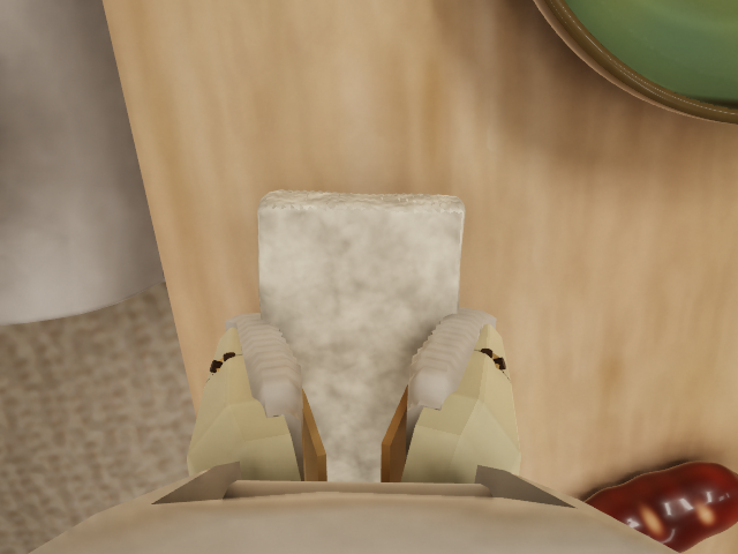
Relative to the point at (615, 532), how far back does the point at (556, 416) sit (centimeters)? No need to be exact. ~20 centimetres
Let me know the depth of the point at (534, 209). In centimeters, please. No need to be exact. ~20 centimetres
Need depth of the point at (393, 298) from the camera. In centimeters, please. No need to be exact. ~14 centimetres
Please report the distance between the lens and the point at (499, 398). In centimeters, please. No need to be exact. ~10 centimetres
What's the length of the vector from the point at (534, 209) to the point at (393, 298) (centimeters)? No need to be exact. ~9 centimetres
